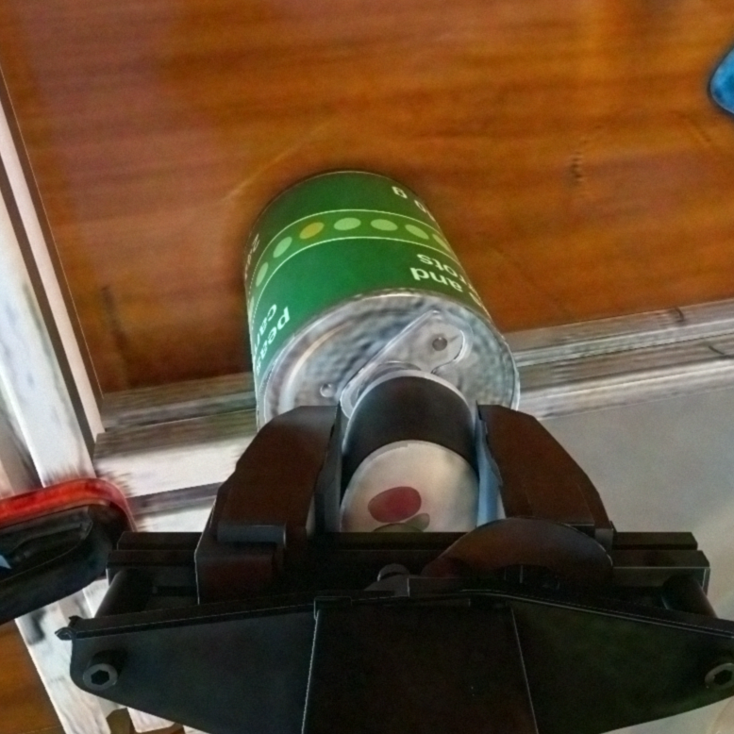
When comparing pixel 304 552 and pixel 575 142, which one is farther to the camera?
pixel 575 142

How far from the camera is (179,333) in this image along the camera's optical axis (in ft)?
0.942

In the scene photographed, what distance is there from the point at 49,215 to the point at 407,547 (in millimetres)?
166

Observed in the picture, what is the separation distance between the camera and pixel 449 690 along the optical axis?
0.359 ft

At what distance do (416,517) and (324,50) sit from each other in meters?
0.141

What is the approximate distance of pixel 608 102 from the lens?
0.877ft

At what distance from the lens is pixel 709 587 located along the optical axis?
24.0 centimetres

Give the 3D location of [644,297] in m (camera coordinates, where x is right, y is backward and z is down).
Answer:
(0.100, -0.310, -0.025)

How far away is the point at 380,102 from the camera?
0.256 m

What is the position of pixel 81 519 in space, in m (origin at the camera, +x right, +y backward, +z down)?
(-0.083, -0.258, 0.044)

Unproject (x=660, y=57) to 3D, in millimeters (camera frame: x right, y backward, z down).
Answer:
(90, -262, -95)

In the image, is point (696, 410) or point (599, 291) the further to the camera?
point (599, 291)

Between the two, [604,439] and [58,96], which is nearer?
[58,96]

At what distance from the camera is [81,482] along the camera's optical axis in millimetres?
262

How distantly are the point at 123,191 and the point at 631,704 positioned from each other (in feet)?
0.648

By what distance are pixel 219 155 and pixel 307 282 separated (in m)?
0.066

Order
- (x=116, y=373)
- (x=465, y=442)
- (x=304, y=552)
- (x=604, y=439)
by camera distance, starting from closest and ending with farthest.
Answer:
(x=304, y=552), (x=465, y=442), (x=604, y=439), (x=116, y=373)

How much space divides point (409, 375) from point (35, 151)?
0.134m

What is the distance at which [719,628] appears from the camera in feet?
0.416

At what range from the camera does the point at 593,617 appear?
0.125 metres

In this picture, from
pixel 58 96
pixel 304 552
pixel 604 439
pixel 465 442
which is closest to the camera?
pixel 304 552

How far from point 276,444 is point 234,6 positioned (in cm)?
13.3

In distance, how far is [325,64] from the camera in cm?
24.7
